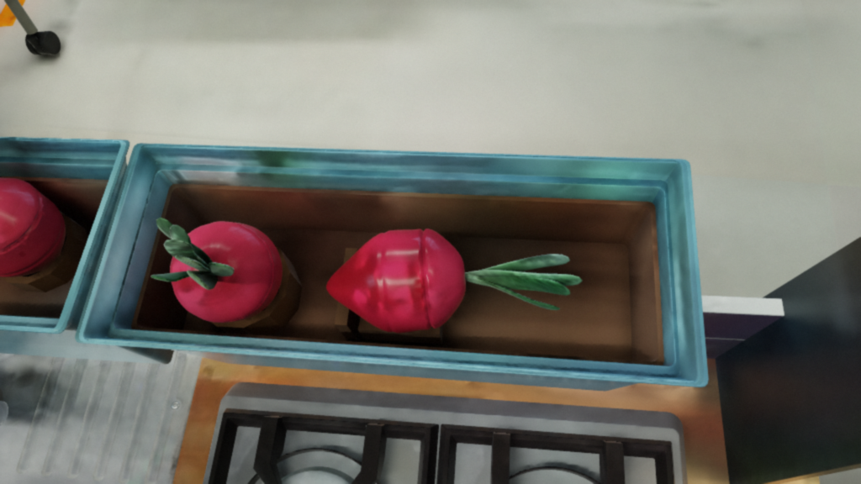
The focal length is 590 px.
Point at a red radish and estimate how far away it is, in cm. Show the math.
Location: (250, 273)
Edges: (169, 266), (281, 278)
Size in pixels = sqrt((281 - 169)^2 + (278 - 266)^2) = 113 px
Actual size: about 4.9 cm
Depth = focal length * actual size / size in pixels = 590 * 4.9 / 113 = 25.6 cm
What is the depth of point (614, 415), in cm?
37.5
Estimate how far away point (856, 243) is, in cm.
24.5
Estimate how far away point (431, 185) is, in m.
0.285
